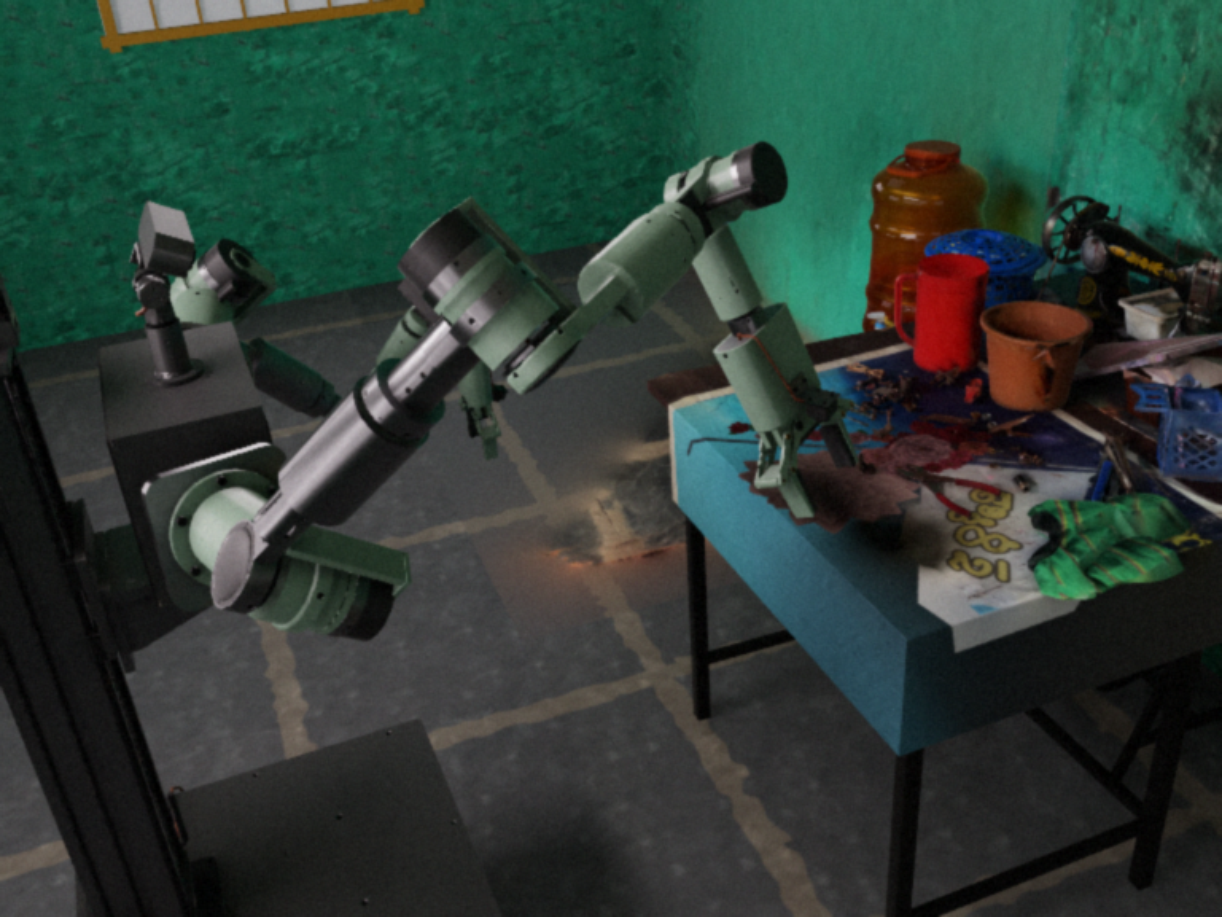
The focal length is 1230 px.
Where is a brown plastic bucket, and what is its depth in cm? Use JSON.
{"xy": [1039, 358], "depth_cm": 201.7}
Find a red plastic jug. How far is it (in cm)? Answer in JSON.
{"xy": [955, 311], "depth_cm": 216.0}
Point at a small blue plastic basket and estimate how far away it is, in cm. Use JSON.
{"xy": [1195, 400], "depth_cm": 188.0}
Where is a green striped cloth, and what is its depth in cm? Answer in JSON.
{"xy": [1111, 554], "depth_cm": 169.5}
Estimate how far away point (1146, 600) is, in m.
1.73
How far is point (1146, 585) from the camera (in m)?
1.72
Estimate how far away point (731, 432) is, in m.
2.10
